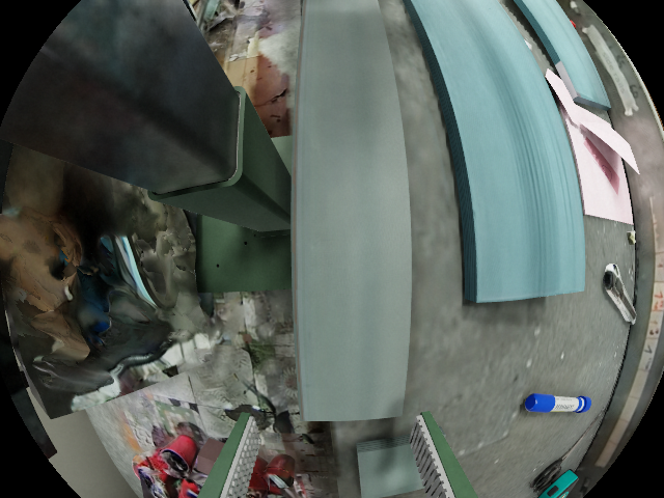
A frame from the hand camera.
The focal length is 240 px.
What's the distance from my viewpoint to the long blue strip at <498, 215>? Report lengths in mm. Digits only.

118

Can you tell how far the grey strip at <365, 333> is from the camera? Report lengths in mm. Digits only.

127

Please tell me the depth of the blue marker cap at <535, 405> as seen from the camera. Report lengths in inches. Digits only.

4.8

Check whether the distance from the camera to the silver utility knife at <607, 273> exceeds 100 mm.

yep

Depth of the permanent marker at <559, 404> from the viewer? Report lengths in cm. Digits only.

12.1

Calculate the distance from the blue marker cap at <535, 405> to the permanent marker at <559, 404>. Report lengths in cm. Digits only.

4.5

